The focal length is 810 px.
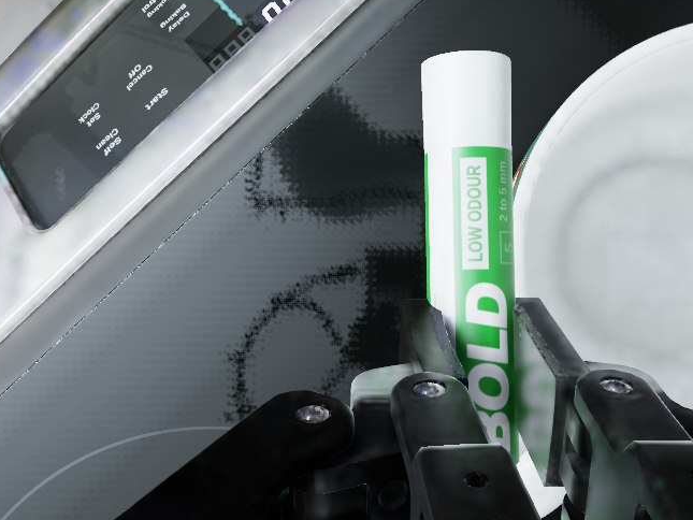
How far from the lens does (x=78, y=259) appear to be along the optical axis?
1.019 feet

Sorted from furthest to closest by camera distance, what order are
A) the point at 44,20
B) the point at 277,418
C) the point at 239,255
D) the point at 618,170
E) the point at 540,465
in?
the point at 44,20 → the point at 239,255 → the point at 618,170 → the point at 540,465 → the point at 277,418

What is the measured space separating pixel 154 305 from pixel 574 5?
193 mm

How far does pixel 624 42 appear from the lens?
0.973 feet

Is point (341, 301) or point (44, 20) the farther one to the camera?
point (44, 20)

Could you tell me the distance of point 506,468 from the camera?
99 millimetres

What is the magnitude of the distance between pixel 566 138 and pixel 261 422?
0.184 m

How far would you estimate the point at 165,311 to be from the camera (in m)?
0.310

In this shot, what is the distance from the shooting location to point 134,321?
0.311m

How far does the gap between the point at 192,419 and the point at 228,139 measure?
108mm

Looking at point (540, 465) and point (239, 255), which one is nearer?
point (540, 465)

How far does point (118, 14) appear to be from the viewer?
1.185 feet

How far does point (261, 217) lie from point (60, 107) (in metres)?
0.118

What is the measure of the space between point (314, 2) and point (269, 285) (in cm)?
10.9

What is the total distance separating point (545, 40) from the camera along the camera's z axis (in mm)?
299

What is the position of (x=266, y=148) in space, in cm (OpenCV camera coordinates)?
(-3.0, -4.2, 30.8)

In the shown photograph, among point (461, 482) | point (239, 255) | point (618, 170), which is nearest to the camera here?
point (461, 482)

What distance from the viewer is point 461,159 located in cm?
16.1

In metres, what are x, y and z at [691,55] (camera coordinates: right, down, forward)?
(0.096, -0.057, 0.227)

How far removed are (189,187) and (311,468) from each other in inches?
8.35

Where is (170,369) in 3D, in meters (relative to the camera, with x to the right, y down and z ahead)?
(-0.067, 0.042, 0.310)

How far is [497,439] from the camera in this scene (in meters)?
0.159

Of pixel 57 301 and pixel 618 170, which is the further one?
pixel 57 301
